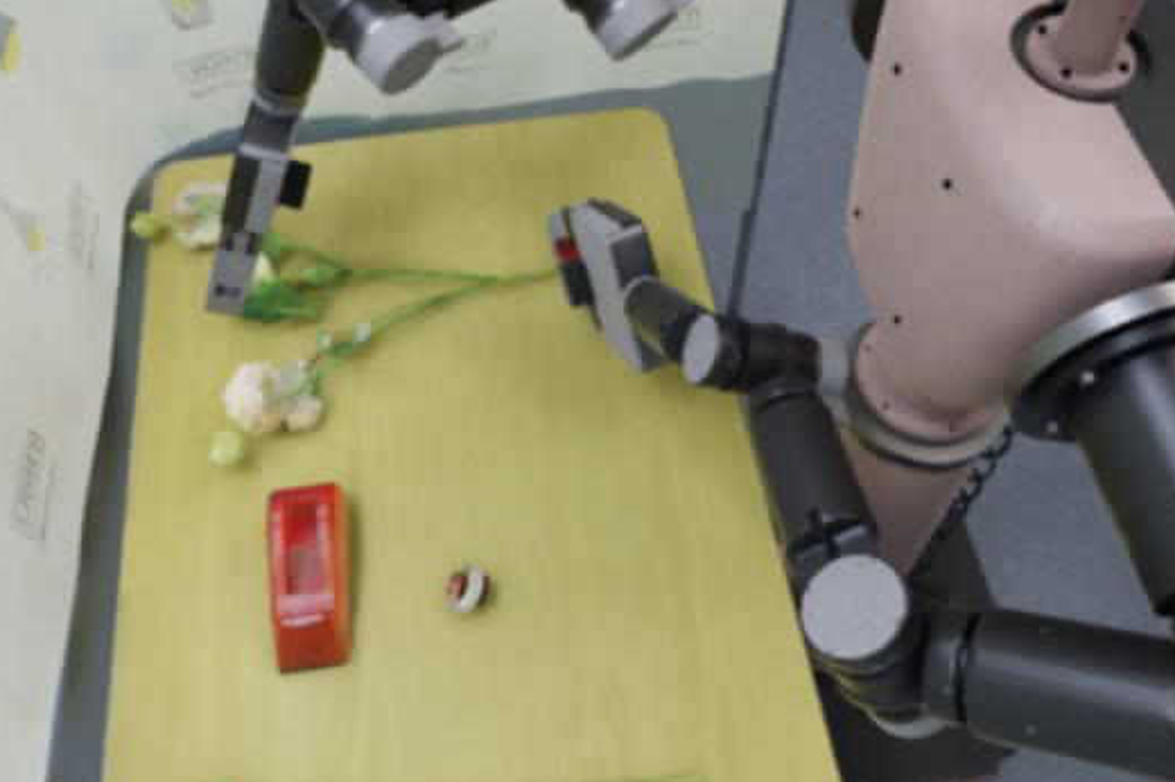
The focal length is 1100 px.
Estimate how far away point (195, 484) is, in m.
1.054
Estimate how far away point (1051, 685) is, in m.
0.646
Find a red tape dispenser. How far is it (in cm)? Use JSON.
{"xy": [324, 645], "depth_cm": 96.0}
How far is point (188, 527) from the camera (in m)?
1.029
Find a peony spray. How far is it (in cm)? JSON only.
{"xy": [190, 222], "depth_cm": 117.3}
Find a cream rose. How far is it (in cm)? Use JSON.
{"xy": [267, 290], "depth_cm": 115.5}
